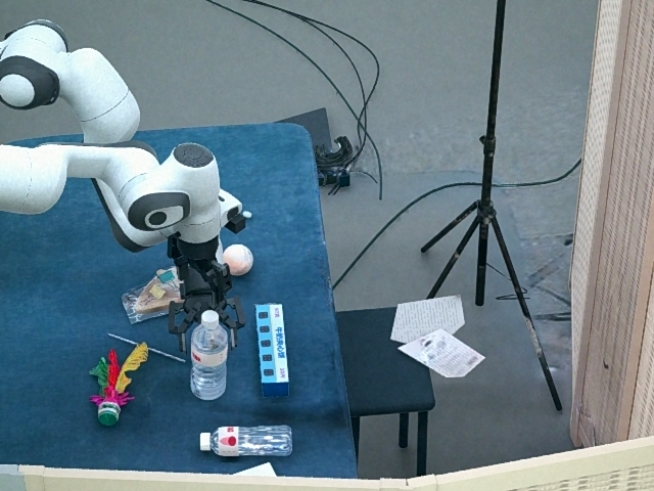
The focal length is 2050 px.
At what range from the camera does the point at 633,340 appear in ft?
10.59

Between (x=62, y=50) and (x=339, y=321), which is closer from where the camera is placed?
(x=62, y=50)

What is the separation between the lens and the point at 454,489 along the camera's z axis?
254.3 centimetres

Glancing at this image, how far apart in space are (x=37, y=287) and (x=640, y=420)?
143.3 cm

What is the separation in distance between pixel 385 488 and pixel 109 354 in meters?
1.57

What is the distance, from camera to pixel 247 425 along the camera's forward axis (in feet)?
12.84

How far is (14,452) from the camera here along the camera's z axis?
386.6cm

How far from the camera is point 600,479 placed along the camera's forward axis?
8.568 feet

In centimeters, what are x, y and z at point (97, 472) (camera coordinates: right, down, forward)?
(-28.5, 28.1, 254.6)

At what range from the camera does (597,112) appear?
14.944 ft

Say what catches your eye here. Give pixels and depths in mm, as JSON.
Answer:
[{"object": "blue cookie box", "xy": [271, 318], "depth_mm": 4057}, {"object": "black tripod", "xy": [486, 210], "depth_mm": 4881}, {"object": "colourful feather shuttlecock", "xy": [110, 407], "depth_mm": 3899}, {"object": "papers", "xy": [432, 351], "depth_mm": 4423}]

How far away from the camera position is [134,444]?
12.728 feet

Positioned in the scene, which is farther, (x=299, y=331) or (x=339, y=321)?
(x=339, y=321)

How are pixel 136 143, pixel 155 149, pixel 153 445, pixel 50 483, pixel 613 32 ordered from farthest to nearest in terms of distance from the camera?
pixel 155 149 → pixel 613 32 → pixel 153 445 → pixel 136 143 → pixel 50 483

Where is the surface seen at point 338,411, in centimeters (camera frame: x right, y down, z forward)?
(2.3, 31.9, 393.5)

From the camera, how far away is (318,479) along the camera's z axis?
2.54 meters

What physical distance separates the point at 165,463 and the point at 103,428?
0.496 feet

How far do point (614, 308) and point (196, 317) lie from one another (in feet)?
3.20
